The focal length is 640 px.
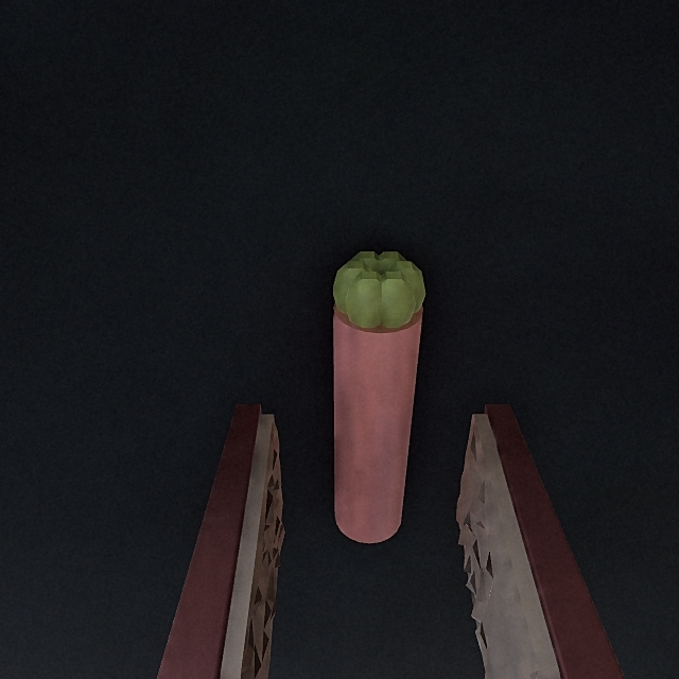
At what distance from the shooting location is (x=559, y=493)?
5.11 inches

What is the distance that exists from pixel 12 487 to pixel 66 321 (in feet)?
0.147

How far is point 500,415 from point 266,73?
5.5 cm

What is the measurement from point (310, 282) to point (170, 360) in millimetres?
28

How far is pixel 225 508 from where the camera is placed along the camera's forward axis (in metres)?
0.078

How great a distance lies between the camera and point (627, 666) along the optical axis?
168mm

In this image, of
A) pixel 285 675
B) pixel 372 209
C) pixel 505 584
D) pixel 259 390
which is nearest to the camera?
pixel 505 584

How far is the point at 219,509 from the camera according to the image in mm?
77

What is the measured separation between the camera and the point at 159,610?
15.2 cm

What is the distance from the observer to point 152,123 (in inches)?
3.14

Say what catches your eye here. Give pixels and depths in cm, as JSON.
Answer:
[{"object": "pink stick", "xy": [368, 349], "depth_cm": 9.1}]

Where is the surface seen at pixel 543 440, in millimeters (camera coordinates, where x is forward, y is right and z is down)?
(121, 38, 19)

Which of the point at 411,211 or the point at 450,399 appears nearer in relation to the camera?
the point at 411,211

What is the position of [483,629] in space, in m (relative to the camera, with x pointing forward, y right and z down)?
(0.085, 0.019, 0.038)

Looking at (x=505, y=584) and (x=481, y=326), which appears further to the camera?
(x=481, y=326)

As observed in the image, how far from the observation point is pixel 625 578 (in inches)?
5.74

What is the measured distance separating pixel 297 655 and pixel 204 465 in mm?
71

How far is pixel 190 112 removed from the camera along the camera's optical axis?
0.079 metres
